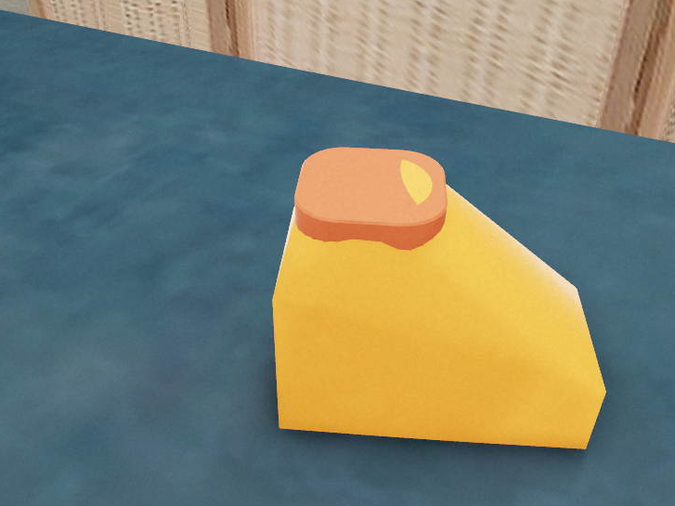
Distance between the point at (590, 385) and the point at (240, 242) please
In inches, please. Close to 4.2 inches.
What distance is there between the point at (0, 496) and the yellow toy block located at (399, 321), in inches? ~3.3 inches
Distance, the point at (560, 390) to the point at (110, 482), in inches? roughly 3.5 inches
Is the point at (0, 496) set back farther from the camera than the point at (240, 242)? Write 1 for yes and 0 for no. 0
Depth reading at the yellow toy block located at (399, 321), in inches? Around 4.9 inches.
